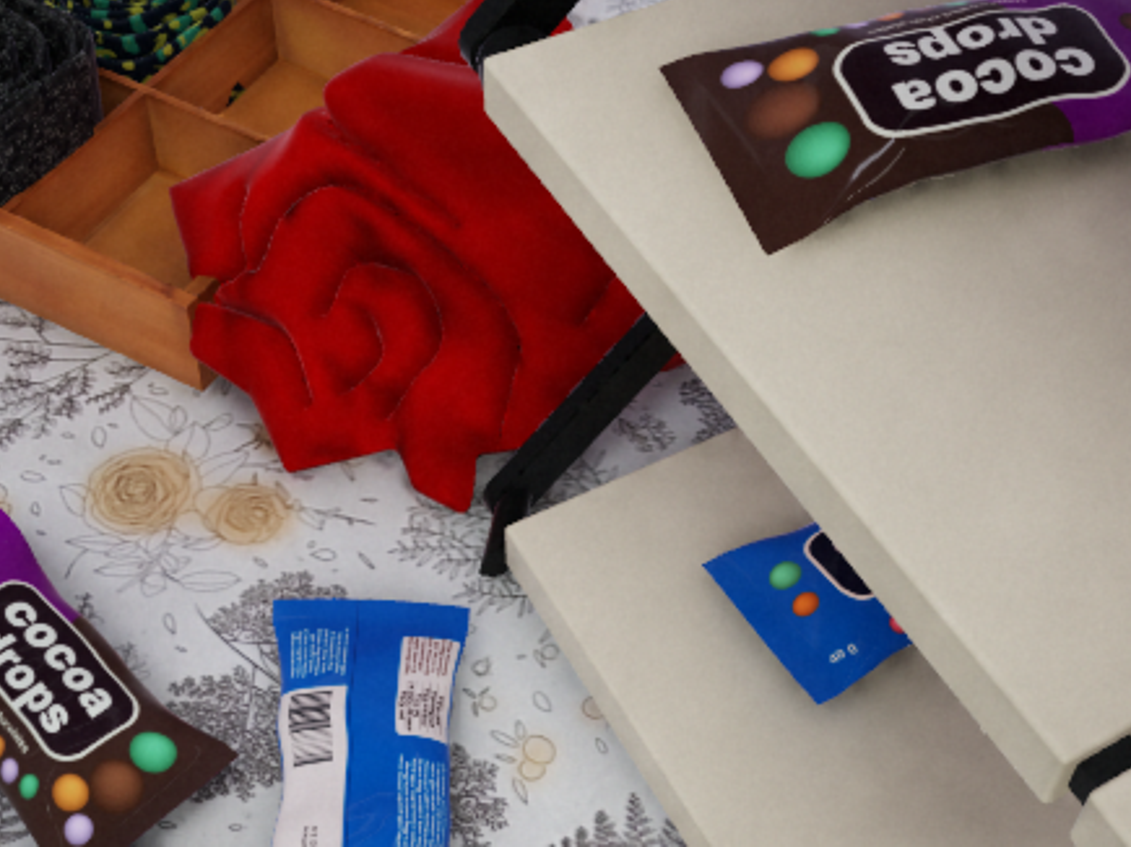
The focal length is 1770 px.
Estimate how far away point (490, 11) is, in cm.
46.7
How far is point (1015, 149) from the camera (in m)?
0.429
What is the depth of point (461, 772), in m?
0.581
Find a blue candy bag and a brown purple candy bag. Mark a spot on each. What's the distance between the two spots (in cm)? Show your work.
Blue candy bag: pixel (362, 772), depth ≈ 55.7 cm
Brown purple candy bag: pixel (14, 715), depth ≈ 56.4 cm
Offset across the image ≈ 11.4 cm
Depth offset = 56.4 - 55.7 = 0.7 cm
Straight-line distance = √(offset across the image² + depth offset²) = √(11.4² + 0.7²) = 11.4 cm
